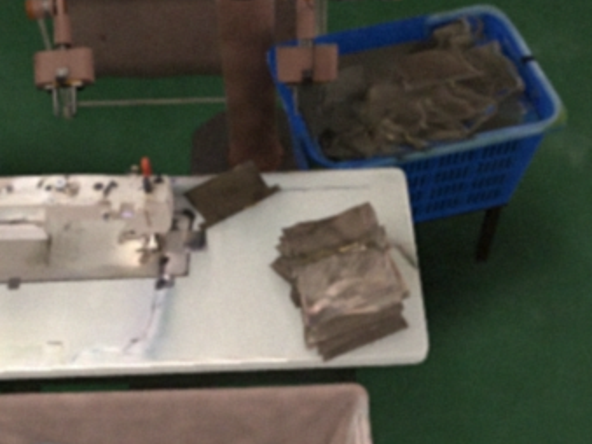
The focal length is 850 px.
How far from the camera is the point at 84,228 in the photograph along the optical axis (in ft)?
6.64

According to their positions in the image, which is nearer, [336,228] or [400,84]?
[336,228]

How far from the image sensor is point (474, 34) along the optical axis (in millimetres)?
2483

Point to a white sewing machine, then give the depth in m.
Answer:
(35, 217), 1.793 m

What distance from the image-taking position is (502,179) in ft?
8.09

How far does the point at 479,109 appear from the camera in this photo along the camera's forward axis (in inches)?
89.21

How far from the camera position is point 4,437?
1.91m

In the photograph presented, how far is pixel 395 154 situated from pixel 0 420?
3.716 feet

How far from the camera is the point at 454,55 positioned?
240.3 centimetres

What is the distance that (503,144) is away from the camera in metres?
2.31

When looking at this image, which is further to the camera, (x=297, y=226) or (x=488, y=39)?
(x=488, y=39)

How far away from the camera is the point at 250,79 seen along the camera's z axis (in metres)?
2.71

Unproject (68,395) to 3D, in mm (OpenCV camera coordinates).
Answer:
(-486, 372, 1832)

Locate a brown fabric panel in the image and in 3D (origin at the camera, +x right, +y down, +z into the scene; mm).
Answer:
(219, 191), at (-188, -75, 2079)

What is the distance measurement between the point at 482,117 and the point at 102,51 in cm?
150.6

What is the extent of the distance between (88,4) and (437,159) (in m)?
1.36

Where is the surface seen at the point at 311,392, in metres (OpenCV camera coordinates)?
(0.032, 0.361, 1.853)

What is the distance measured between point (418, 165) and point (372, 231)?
1.754ft

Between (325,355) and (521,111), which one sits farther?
(521,111)
